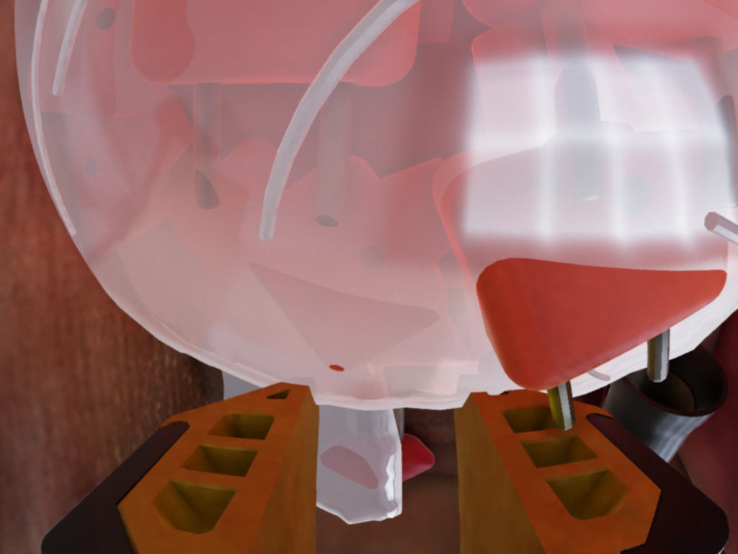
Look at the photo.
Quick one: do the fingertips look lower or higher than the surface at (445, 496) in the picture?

Higher.

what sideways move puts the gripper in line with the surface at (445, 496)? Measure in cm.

2.6 cm to the right.

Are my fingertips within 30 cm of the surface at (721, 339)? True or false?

True.

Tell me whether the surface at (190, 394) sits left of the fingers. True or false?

True.

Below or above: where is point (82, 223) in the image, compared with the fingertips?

Above.

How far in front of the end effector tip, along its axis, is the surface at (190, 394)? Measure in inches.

0.7 in.

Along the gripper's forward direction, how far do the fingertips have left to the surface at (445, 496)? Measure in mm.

7 mm.

